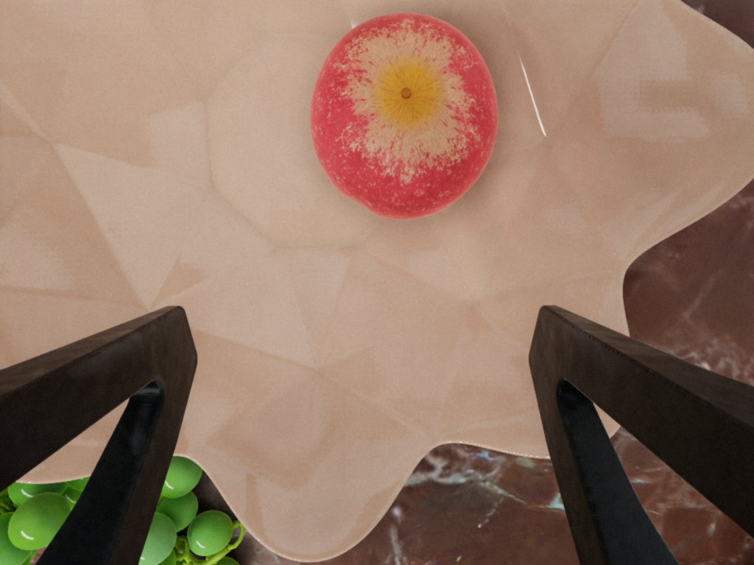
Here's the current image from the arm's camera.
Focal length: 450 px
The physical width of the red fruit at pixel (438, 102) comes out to 5.3 cm.
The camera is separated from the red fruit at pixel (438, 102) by 11.7 cm.
